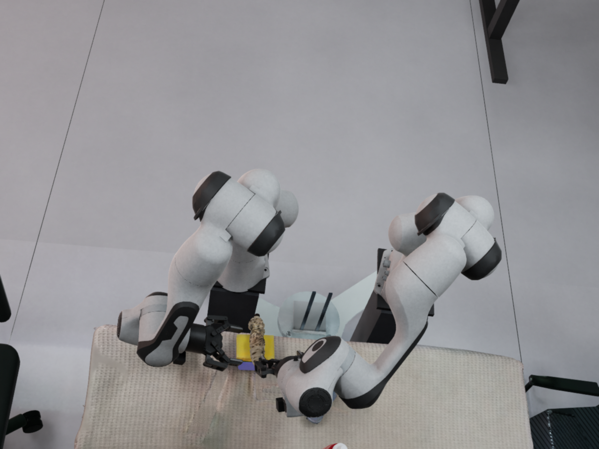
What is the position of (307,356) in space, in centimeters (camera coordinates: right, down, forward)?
(1.8, 28.5, 180.5)

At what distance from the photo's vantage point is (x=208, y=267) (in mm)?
1792

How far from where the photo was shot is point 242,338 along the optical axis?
2.240m

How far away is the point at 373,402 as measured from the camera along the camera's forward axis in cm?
181.7

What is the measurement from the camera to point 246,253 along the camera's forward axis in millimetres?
2250

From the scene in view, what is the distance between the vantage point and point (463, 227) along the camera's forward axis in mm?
1825

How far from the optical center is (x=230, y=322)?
100.83 inches

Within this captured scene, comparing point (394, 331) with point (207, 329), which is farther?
point (394, 331)

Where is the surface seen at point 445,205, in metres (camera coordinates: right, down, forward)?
(0.320, -0.043, 1.833)

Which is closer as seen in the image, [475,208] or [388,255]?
[475,208]

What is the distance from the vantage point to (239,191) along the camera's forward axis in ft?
5.903

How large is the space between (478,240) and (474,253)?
0.102ft

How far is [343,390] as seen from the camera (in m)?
1.801

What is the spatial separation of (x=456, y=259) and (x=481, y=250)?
9.9 cm

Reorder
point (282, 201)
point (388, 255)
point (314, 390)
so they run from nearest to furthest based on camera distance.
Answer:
point (314, 390), point (282, 201), point (388, 255)

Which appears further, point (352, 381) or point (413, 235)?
point (413, 235)

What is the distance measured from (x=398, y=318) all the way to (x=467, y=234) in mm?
239

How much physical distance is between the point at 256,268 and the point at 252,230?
581 millimetres

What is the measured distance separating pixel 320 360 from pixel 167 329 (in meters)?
0.374

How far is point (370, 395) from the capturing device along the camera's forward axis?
5.914 ft

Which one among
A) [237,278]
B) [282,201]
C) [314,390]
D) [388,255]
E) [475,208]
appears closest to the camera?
[314,390]

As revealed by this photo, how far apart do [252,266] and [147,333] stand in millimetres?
438

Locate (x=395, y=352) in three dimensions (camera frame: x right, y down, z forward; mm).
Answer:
(207, 277, 1811)
